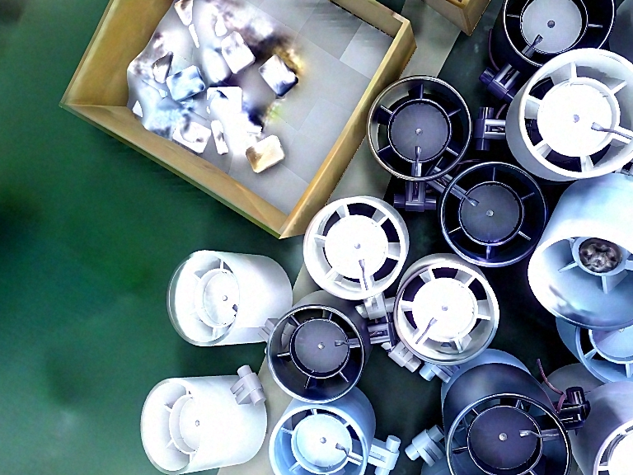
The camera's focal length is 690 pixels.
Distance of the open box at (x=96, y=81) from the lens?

42.3 cm

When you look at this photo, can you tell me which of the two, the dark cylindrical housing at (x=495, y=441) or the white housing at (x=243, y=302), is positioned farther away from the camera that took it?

the white housing

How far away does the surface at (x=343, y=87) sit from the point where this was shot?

42.4 cm

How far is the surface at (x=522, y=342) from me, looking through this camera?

42.0 cm

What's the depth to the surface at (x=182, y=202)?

46.8 cm

